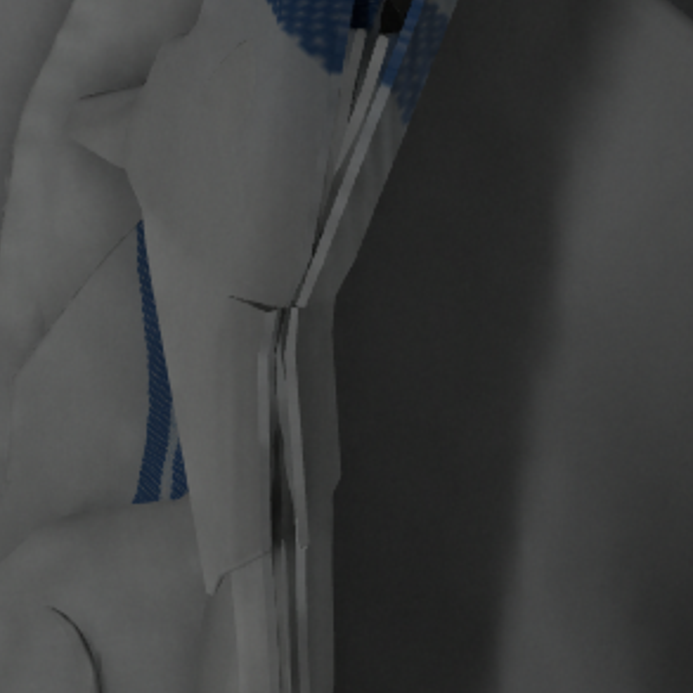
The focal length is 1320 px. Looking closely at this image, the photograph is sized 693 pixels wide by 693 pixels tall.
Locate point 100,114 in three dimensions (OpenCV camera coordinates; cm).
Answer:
(-4.2, -3.9, 21.9)

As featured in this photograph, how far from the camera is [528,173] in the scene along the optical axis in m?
0.225

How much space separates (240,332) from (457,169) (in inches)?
2.96

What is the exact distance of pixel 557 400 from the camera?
0.778ft

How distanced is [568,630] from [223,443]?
103 millimetres

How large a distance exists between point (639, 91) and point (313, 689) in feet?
0.352

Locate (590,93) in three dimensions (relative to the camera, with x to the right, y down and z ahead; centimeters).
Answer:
(4.0, -4.2, 21.8)

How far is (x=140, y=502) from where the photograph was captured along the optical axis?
25.2 centimetres

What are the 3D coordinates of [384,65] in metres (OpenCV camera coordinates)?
(0.005, -0.034, 0.158)

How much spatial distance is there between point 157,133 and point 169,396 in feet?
0.200

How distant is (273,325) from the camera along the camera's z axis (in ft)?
0.542

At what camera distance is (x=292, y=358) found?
16.8 centimetres

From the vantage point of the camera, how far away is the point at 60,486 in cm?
25.1

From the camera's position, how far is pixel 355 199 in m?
0.164

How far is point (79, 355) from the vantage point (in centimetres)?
23.9

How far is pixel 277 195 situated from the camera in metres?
0.162
